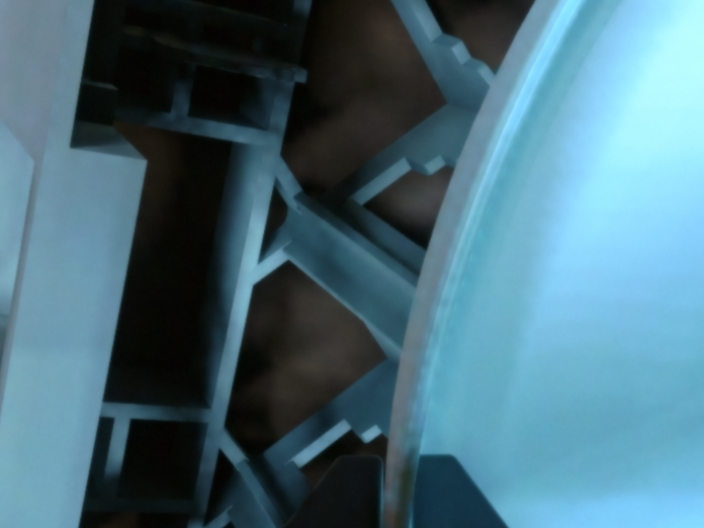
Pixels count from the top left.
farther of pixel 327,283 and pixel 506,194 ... pixel 327,283
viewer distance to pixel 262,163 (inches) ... 7.9
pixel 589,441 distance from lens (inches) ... 4.6
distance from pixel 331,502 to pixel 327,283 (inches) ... 3.7
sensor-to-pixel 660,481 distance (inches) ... 4.8
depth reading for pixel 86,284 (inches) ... 4.3
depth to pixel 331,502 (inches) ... 3.7
